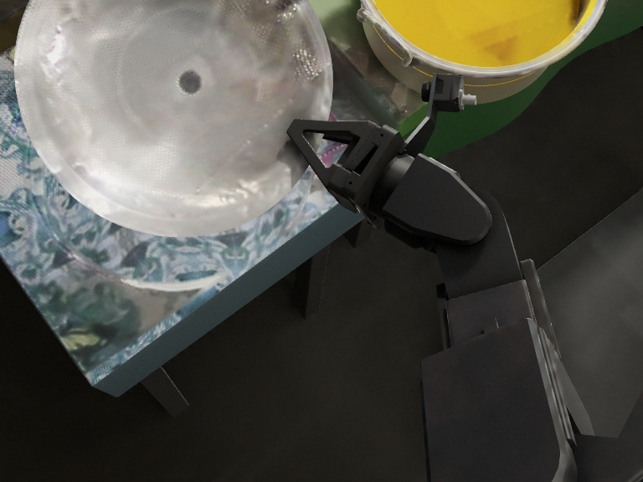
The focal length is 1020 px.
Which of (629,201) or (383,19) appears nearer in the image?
(383,19)

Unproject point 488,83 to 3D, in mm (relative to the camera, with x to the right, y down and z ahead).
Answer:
(180, -170, 1097)

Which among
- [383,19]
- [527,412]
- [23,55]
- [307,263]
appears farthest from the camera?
[307,263]

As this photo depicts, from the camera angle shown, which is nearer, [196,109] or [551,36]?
[196,109]

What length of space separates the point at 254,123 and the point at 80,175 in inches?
6.20

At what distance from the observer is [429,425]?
23.77 inches

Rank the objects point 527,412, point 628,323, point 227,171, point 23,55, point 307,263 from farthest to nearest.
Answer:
point 628,323 → point 307,263 → point 227,171 → point 23,55 → point 527,412

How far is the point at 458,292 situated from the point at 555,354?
0.140m

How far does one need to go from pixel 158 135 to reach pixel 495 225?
11.77 inches

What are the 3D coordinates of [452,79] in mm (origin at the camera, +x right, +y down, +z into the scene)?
(107, -132, 836)

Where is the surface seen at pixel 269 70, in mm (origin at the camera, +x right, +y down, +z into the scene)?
(-46, -150, 895)

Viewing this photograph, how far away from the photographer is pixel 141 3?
0.874 metres

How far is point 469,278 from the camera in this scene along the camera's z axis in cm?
77.7

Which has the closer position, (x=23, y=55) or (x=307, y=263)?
(x=23, y=55)

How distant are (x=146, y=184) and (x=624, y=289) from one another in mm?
1019

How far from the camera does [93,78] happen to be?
86.2 cm

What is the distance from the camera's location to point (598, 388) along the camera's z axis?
5.242ft

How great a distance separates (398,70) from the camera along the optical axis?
1.143 m

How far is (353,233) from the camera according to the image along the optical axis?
1824mm

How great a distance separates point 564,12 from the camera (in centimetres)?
113.1

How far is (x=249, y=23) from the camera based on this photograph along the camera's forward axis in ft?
2.931

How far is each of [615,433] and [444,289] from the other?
35.58 inches
